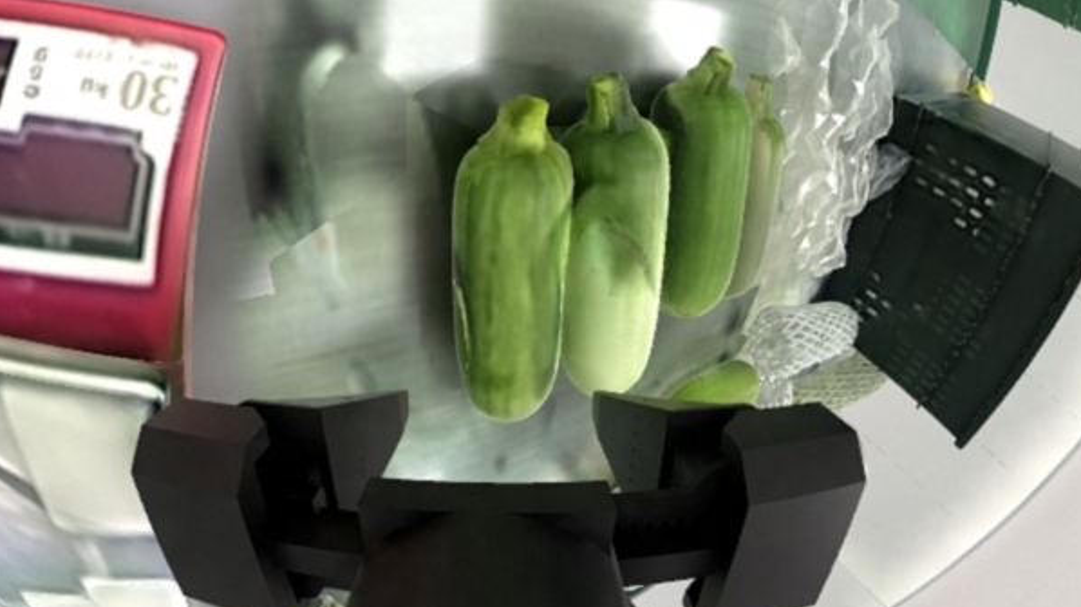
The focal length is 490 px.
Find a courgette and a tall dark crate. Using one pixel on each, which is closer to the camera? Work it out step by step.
Courgette: pixel (494, 244), depth ≈ 22.7 cm
Tall dark crate: pixel (1015, 205), depth ≈ 36.6 cm
Compare the depths: 22.7 < 36.6
Closer: courgette
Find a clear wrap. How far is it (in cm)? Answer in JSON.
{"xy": [855, 62], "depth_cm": 38.0}
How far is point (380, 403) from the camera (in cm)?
15.4
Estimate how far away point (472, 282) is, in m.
0.24
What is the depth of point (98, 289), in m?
0.11
